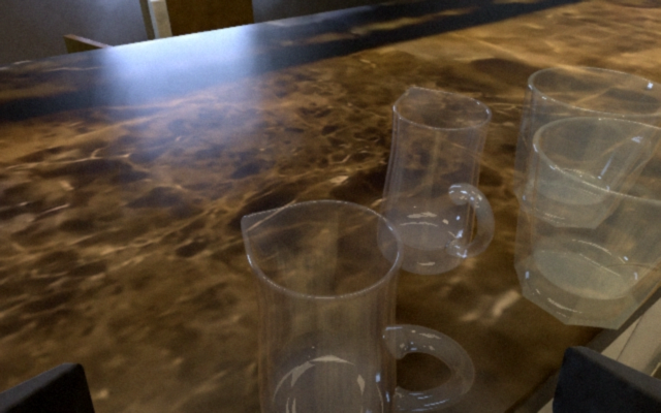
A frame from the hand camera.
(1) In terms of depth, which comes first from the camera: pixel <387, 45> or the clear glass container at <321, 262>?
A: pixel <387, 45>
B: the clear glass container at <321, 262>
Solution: B
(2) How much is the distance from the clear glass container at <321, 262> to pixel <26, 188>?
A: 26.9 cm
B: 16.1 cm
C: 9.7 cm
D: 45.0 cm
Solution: A
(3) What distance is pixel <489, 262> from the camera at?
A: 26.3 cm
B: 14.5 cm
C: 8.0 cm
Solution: A
